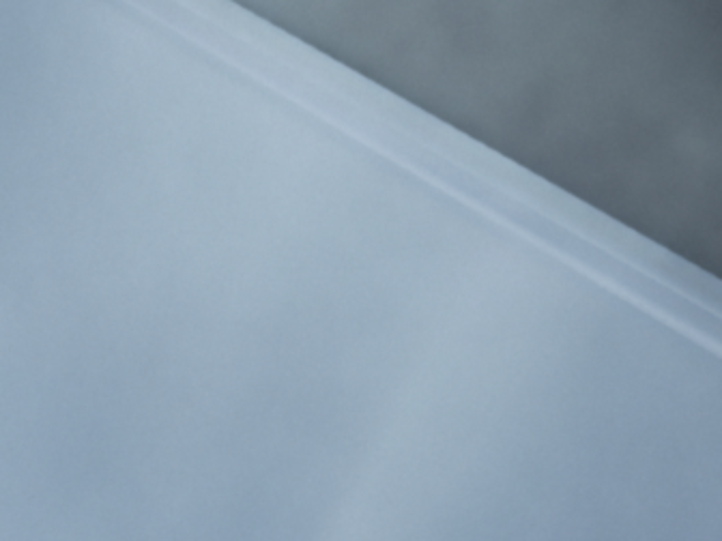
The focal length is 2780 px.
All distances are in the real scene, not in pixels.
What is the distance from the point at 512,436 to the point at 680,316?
46mm

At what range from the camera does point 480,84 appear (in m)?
0.631

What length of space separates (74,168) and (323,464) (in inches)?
3.42

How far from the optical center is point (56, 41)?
0.627 meters

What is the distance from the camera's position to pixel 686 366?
24.12 inches

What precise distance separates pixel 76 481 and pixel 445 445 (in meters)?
0.081

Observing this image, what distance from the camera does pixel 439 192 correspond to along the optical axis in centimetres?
62.1

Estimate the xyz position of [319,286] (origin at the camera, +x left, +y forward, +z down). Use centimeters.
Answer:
(0.9, 61.5, 0.4)

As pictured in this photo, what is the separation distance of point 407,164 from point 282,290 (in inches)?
1.59

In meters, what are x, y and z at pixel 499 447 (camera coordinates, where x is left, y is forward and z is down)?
(-0.030, 0.607, 0.039)

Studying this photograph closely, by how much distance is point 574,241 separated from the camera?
2.032ft

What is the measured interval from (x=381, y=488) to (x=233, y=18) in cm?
11.3

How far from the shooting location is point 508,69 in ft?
2.071

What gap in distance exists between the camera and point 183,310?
613 mm

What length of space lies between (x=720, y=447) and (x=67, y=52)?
0.170 meters

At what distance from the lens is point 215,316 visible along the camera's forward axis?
612mm

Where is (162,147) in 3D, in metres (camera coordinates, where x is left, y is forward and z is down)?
(0.044, 0.621, -0.028)

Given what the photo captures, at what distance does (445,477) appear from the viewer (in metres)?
0.605
